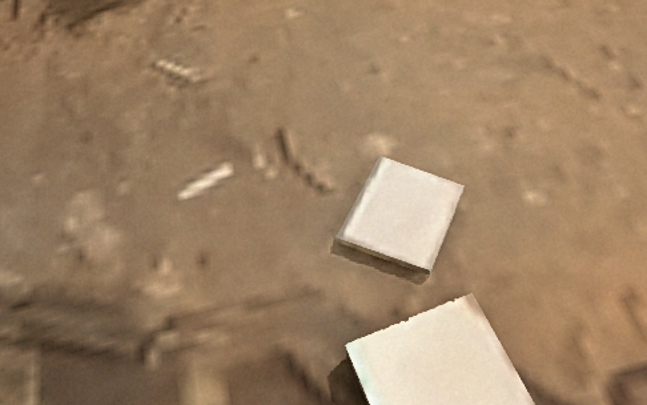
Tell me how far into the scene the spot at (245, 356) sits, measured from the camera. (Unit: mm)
About 132mm
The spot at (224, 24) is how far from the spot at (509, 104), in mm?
About 82mm
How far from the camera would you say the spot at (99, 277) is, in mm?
About 144mm
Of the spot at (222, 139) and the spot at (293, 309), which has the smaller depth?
The spot at (293, 309)
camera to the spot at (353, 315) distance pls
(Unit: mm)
About 134mm
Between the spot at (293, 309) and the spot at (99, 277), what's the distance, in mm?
About 45mm
